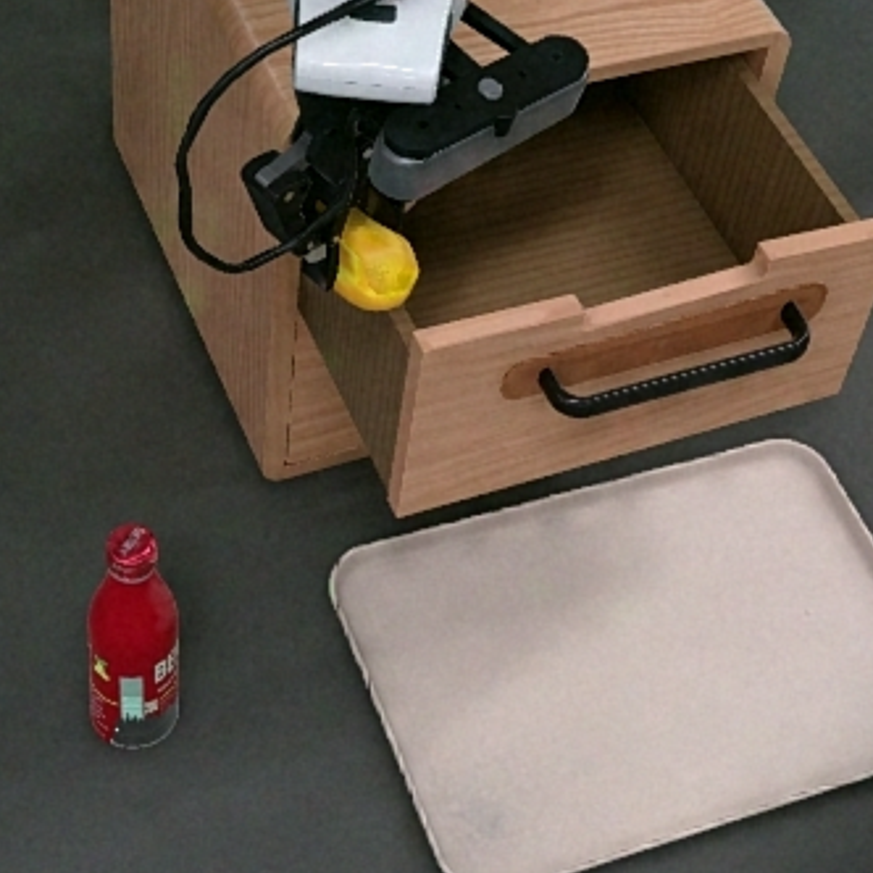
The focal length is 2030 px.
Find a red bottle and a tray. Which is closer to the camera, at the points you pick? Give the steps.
Red bottle: at (127, 613), depth ≈ 116.0 cm
Tray: at (495, 706), depth ≈ 131.0 cm
Compare the depths: 116.0 < 131.0
Answer: red bottle
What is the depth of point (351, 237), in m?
1.06
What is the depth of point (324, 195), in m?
1.03
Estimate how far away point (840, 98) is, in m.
1.76
